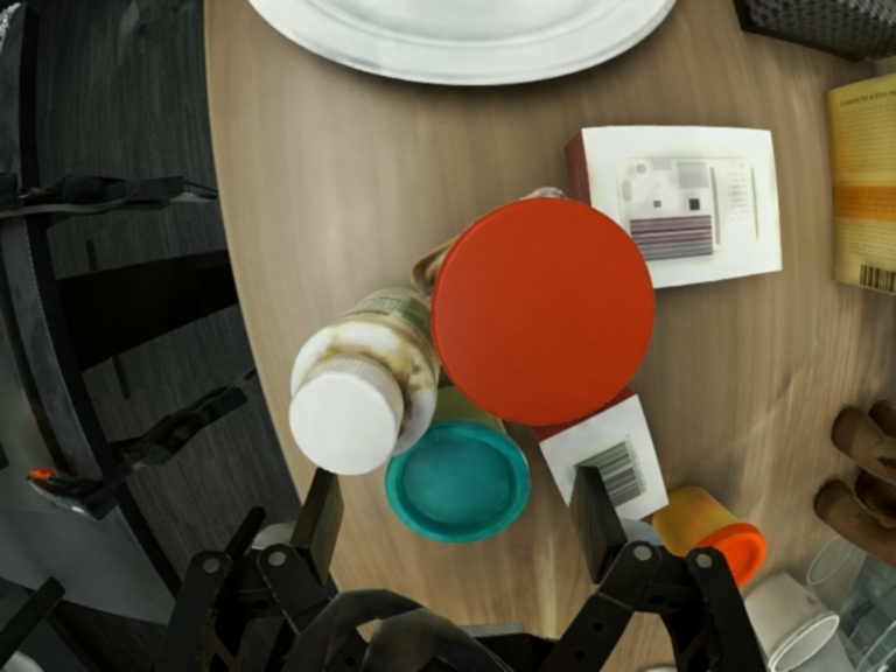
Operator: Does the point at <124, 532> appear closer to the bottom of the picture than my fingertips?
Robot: yes
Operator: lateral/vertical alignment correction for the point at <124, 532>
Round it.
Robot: left by 0.28 m; down by 0.15 m
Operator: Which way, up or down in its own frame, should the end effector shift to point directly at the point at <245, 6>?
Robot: up
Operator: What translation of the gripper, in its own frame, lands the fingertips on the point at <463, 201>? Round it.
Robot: right by 0.00 m; up by 0.09 m; forward by 0.06 m
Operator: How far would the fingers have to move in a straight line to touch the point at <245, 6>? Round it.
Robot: approximately 0.23 m
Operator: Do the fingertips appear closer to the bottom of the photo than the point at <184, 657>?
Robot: no
